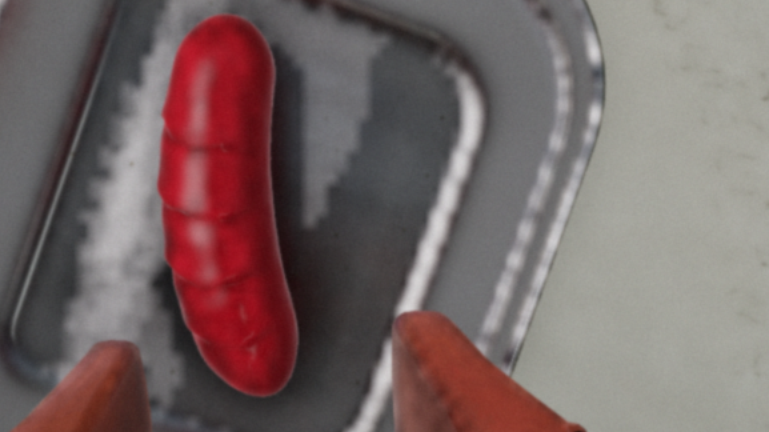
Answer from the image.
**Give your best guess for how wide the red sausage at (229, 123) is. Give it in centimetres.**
about 2.8 cm

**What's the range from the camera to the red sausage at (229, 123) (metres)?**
about 0.193 m

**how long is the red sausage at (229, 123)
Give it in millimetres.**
about 91 mm

